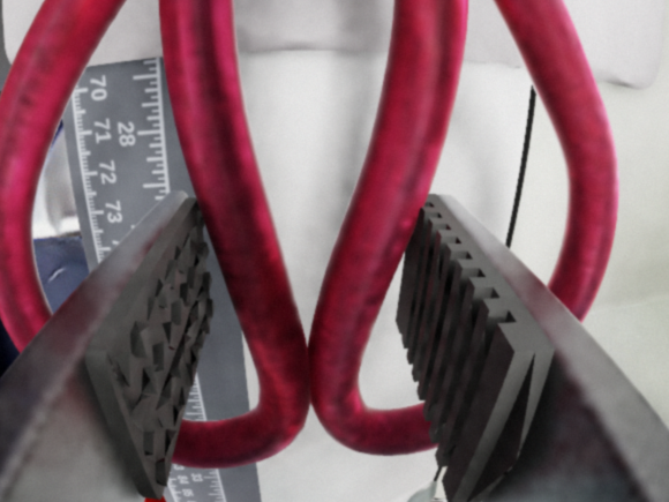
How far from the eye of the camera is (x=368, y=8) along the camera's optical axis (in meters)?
0.079

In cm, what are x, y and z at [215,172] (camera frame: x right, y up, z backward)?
(-1.5, 1.0, -5.4)

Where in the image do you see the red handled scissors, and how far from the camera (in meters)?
(245, 436), 0.079 meters

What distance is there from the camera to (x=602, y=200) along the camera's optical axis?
65 mm

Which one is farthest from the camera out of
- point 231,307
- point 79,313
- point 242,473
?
point 242,473

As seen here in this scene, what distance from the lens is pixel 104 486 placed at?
0.101 ft

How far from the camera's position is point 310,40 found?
0.081 m

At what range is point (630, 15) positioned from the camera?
85 mm

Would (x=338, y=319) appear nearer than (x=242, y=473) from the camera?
Yes

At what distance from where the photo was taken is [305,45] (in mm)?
82

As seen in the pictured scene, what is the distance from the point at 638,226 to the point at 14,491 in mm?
162

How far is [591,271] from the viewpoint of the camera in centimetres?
7.2

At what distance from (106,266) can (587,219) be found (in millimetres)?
75

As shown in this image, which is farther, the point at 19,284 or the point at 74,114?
the point at 74,114

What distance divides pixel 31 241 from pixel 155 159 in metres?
0.037

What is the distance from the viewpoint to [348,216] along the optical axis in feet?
0.209

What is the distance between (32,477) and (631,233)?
0.158 metres

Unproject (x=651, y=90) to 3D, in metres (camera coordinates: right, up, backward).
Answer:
(0.096, 0.048, -0.100)
